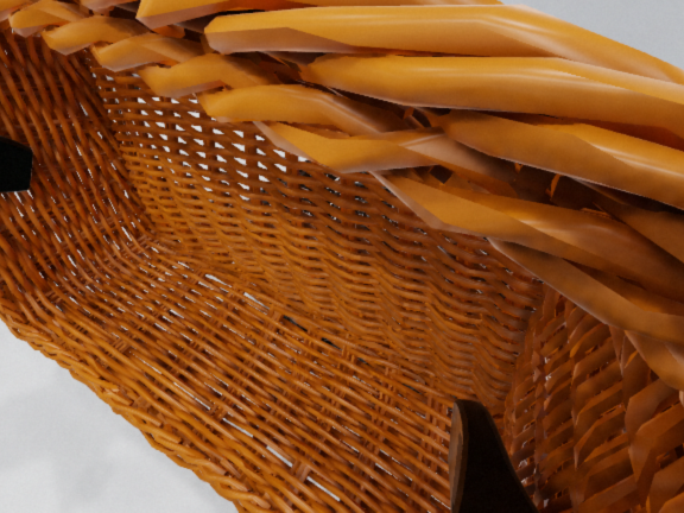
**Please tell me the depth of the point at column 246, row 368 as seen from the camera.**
224 mm

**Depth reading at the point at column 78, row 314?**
259 mm

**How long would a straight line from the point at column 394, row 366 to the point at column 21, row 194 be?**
204 mm

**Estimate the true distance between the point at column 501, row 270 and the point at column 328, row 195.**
68 mm

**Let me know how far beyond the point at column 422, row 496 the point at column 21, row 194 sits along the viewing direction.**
65 mm

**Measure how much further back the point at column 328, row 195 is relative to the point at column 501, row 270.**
31 mm

